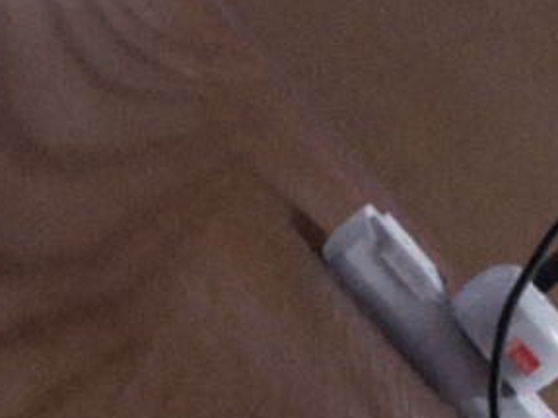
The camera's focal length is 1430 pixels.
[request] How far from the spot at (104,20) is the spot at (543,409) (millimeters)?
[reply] 260
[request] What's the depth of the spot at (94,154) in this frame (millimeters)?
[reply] 420
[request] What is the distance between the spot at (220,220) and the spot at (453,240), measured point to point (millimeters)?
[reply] 591
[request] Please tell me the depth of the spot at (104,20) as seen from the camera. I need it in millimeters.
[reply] 590
